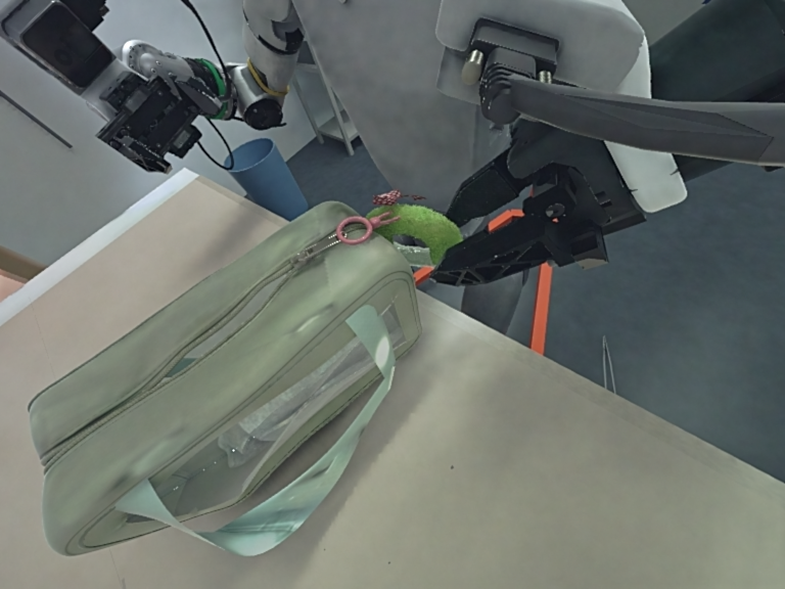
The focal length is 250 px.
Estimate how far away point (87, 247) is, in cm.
55.2
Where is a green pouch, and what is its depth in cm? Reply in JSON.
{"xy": [289, 360], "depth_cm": 14.1}
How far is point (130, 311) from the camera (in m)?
0.413
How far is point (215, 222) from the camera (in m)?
0.491
